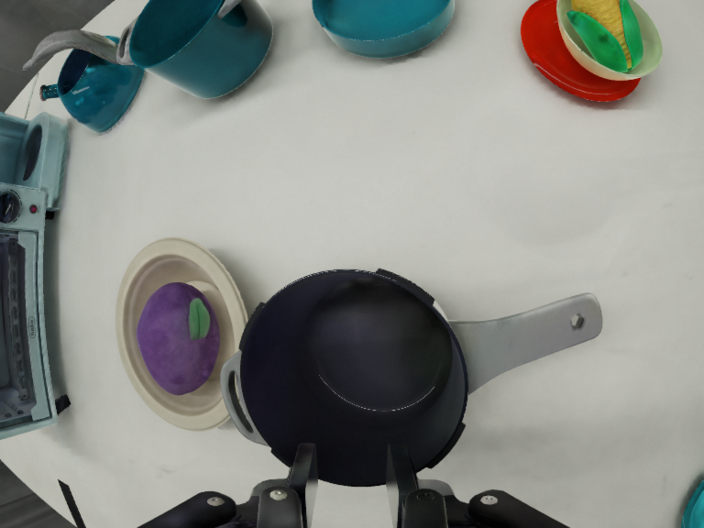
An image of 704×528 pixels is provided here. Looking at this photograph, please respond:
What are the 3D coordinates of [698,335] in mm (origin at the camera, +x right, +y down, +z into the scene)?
(251, 52, 171)

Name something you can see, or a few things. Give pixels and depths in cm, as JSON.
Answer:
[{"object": "teal pot", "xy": [240, 40], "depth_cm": 23.8}, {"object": "purple toy", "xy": [171, 357], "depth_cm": 22.9}, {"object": "black pot", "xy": [341, 380], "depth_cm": 24.9}, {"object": "teal kettle", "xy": [93, 92], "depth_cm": 29.2}]

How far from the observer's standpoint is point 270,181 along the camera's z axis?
27.3cm

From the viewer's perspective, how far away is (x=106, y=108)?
12.45 inches

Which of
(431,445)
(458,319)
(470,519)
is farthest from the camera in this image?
(458,319)

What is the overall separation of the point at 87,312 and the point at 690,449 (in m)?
0.62

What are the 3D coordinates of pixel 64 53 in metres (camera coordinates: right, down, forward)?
(-0.526, -0.385, 0.427)

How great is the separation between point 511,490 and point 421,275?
17.7 centimetres

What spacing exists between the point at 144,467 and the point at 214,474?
0.382ft

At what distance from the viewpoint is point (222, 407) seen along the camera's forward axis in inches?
9.41

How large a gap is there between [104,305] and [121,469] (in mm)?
213

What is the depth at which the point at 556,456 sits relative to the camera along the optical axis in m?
0.20

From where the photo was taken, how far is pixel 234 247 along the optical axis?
282 millimetres

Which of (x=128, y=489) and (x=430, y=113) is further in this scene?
(x=128, y=489)

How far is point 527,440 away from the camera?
0.21 meters

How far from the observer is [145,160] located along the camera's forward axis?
322 millimetres

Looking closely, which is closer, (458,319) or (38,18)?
(458,319)

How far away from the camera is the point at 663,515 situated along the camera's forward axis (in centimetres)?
16.4
